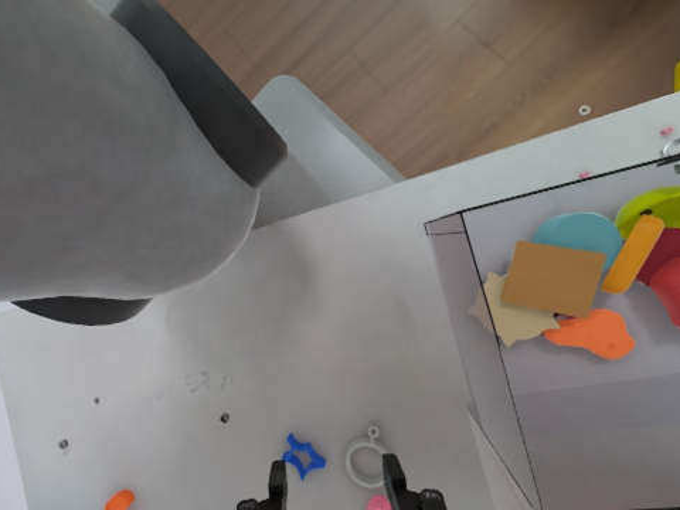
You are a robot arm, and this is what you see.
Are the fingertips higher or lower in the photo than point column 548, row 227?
lower
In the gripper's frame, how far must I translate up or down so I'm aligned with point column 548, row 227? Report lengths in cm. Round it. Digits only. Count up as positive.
15
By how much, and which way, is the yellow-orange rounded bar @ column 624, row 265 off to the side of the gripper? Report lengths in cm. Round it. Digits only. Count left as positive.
-23
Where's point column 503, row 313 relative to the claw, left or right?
right
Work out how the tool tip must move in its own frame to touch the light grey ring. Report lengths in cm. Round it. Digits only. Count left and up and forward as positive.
(-6, -11, 13)
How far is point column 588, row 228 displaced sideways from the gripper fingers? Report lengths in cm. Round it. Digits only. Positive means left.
-21
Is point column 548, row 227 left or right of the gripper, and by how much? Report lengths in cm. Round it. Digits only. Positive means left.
-19
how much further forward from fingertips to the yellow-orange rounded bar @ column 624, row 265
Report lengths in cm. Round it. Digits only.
7
